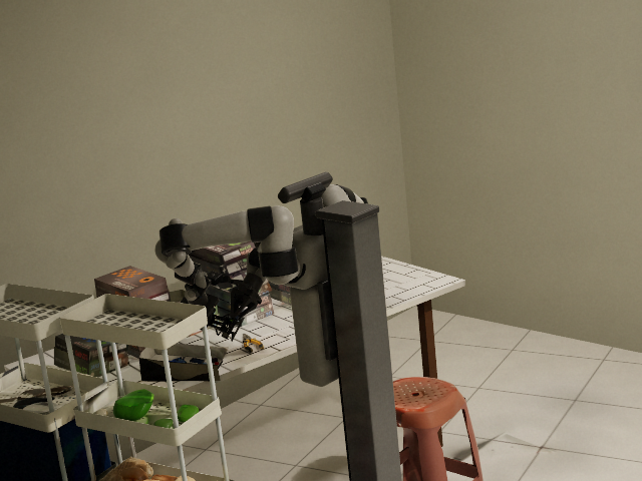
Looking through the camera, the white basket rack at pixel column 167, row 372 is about 2.69 m away.
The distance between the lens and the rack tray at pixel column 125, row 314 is 2.92 m.
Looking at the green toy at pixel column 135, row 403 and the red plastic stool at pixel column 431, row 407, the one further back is the red plastic stool.
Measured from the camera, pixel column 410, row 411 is 3.50 m away.
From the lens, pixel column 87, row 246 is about 4.10 m away.
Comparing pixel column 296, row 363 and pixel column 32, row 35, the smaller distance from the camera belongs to pixel column 32, row 35.
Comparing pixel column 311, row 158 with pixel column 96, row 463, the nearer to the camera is pixel column 96, row 463.
